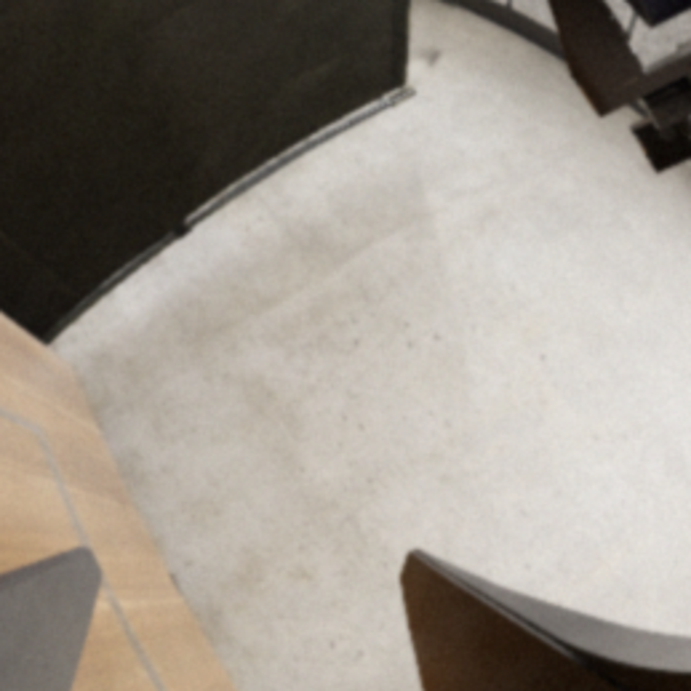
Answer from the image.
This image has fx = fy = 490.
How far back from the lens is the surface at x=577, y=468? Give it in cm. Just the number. 73.8
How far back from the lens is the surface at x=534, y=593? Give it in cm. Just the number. 65.1
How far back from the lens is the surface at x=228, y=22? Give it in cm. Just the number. 60.2
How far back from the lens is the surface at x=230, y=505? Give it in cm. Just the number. 73.1
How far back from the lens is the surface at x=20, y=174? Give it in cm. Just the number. 55.7
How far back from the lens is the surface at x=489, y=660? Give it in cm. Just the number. 5.9
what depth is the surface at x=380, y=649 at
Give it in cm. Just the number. 62.2
